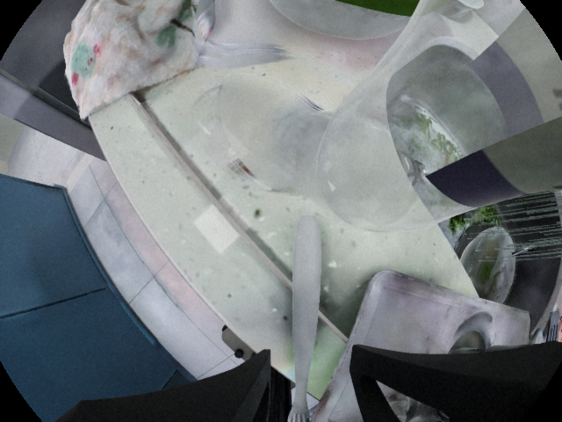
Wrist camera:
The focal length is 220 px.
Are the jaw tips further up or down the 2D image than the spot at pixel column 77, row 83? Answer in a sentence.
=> The jaw tips are further down in the 2D image.
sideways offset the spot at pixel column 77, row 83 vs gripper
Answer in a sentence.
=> The off-center distance of the spot at pixel column 77, row 83 from the gripper centerline is 0.199 m to the left.
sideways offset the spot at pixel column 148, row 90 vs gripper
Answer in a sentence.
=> The off-center distance of the spot at pixel column 148, row 90 from the gripper centerline is 0.123 m to the left.
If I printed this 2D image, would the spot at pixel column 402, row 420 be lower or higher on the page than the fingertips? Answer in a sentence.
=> The spot at pixel column 402, row 420 is lower in the 2D image.
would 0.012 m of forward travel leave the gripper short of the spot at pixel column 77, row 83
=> yes
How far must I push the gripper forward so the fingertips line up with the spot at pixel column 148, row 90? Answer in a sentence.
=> To be level with the spot at pixel column 148, row 90, the gripper must still advance 0.053 m.
